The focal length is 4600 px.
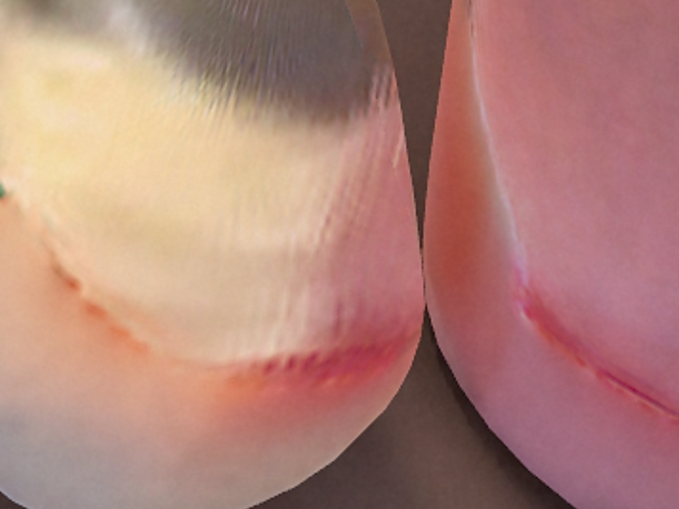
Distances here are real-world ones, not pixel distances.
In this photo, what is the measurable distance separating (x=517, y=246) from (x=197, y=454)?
58 mm

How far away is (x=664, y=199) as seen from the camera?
56.8cm

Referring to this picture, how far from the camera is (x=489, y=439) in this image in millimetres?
645

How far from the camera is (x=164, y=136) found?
570 mm

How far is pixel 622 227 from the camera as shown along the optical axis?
1.900 feet

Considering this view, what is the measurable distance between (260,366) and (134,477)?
21mm

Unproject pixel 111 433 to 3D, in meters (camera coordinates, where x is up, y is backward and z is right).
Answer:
(-0.022, -0.568, -0.028)

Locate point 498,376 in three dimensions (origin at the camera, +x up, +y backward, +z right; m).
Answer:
(-0.017, -0.629, 0.022)

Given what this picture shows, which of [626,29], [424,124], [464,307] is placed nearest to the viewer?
[626,29]

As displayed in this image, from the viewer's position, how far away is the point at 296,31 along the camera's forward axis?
0.574 m

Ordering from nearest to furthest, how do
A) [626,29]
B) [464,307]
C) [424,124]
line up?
[626,29], [464,307], [424,124]

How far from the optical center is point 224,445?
1.882 ft

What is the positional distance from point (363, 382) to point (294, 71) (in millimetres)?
41

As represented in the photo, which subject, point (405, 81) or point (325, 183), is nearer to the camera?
point (325, 183)

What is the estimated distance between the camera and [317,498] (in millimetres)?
632

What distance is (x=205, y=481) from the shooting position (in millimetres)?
578

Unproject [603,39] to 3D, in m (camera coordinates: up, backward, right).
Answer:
(0.026, -0.555, 0.032)

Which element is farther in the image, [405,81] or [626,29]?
[405,81]

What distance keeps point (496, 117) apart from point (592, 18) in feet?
0.132

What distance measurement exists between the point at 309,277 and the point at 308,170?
0.013m

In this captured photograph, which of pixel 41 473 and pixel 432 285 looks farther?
pixel 432 285

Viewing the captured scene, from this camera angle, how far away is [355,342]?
1.896 feet
